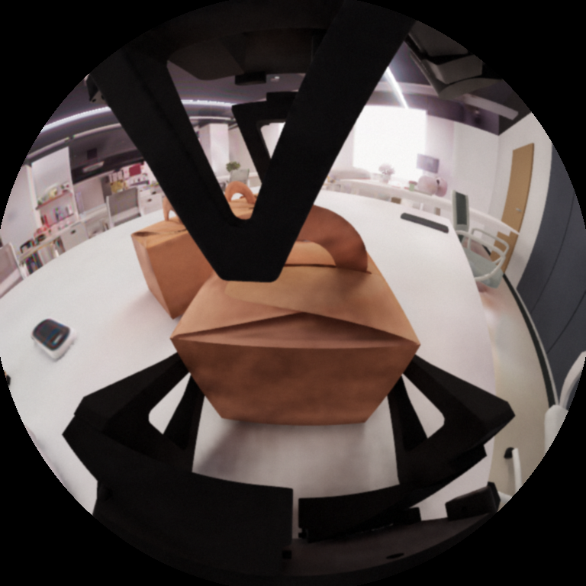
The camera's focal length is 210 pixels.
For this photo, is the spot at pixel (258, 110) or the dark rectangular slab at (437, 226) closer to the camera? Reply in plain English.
For the spot at pixel (258, 110) versus the dark rectangular slab at (437, 226), closer to the camera is the spot at pixel (258, 110).
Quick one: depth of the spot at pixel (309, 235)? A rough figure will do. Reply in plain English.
Along the camera's viewing axis, the spot at pixel (309, 235) is 9 centimeters out.
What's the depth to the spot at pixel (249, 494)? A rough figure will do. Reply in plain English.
The camera sees the spot at pixel (249, 494) at a depth of 3 centimeters.
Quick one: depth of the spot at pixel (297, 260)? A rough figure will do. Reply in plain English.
The spot at pixel (297, 260) appears at a camera distance of 11 centimeters.
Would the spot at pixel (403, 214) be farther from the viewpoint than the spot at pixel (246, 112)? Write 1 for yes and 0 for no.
1
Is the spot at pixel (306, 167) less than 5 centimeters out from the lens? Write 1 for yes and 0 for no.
1
